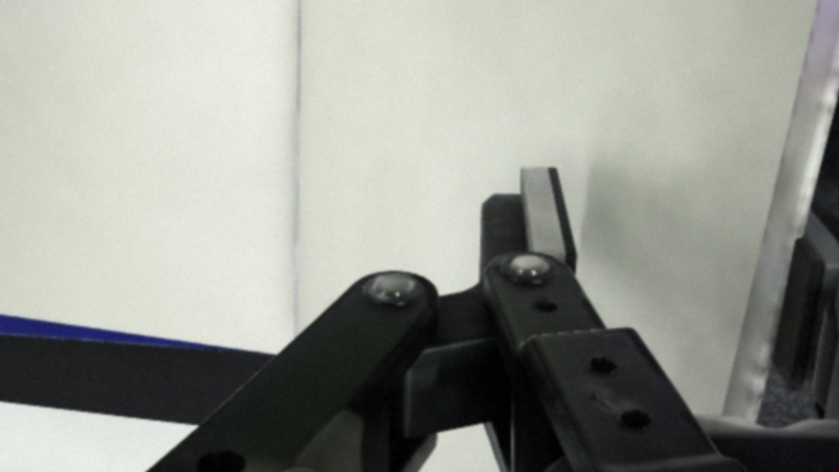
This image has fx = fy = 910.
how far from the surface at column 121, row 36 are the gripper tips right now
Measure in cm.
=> 19.4 centimetres in a straight line.
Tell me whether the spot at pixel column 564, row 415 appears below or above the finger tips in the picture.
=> The spot at pixel column 564, row 415 appears below the finger tips in the picture.
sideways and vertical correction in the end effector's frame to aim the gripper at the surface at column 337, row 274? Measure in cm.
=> The gripper should go 7.3 centimetres left and 6.4 centimetres down.
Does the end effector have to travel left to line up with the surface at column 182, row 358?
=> yes
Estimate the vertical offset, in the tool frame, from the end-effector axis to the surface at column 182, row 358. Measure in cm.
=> Move 17.0 centimetres down.
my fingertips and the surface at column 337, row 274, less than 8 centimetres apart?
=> no
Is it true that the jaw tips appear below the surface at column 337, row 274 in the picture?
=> No.
